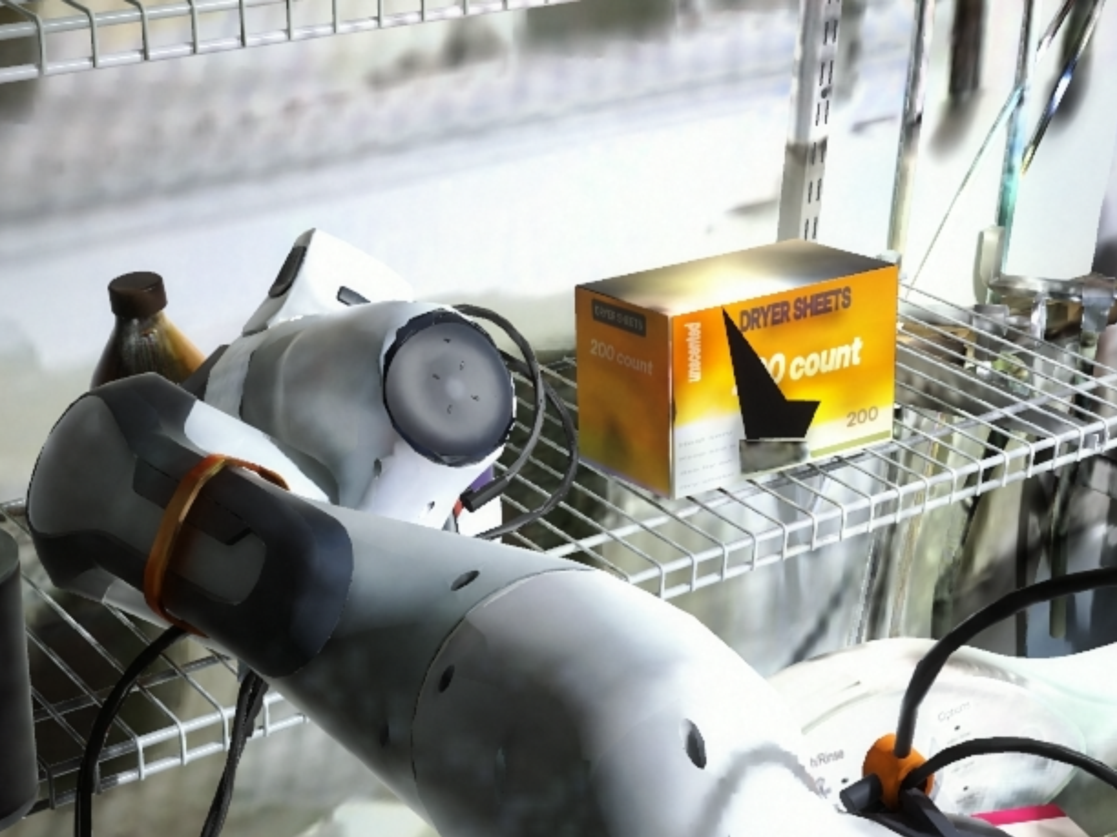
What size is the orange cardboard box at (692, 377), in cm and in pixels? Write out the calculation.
Physical size ≈ 21.4 cm
Endpoints: (577, 402), (896, 334)
Apparent size = √((896 - 577)² + (402 - 334)²) = 326 px
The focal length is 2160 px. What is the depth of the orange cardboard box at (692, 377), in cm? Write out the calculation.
Distance from the camera = focal length × physical size / apparent size = 2160 × 21.4 / 326 = 141.8 cm
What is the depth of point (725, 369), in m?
1.36
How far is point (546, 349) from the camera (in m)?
1.65
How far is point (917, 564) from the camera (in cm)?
203.5
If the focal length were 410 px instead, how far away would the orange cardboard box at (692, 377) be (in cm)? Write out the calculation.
Distance from the camera = focal length × physical size / apparent size = 410 × 21.4 / 326 = 26.9 cm
